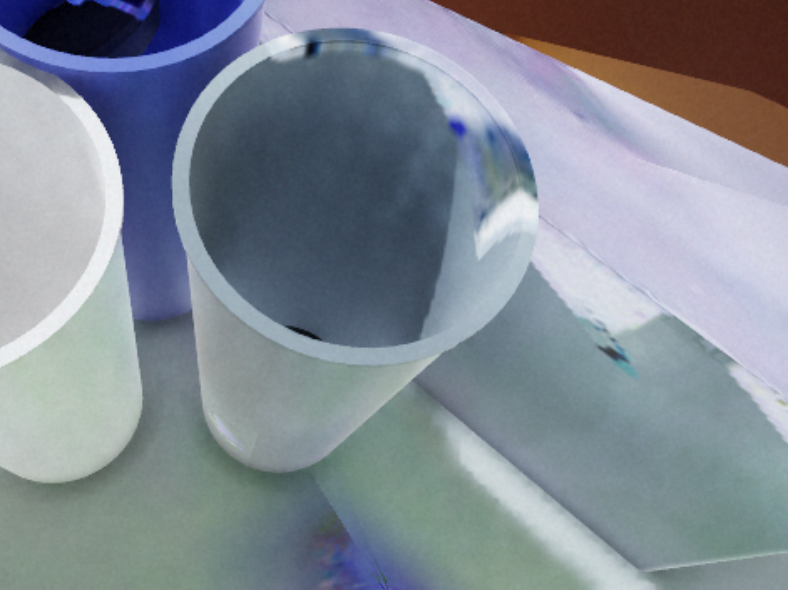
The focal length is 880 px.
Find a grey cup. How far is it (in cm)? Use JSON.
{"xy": [343, 288], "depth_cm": 28.3}
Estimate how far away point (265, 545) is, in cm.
30.4
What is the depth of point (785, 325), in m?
0.205
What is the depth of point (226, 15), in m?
0.231
